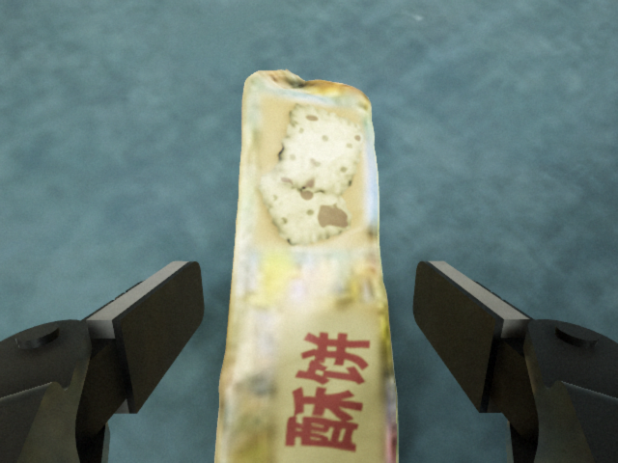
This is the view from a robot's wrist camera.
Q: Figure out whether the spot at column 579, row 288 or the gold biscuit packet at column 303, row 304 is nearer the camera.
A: The gold biscuit packet at column 303, row 304
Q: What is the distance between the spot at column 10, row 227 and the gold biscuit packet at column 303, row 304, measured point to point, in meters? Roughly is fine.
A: 0.17 meters
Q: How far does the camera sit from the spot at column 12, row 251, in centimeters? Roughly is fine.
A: 14 centimeters
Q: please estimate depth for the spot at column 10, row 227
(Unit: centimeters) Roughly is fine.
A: 14 centimeters
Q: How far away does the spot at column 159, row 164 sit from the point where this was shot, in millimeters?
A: 151 millimeters
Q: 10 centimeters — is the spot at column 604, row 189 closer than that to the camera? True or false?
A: False
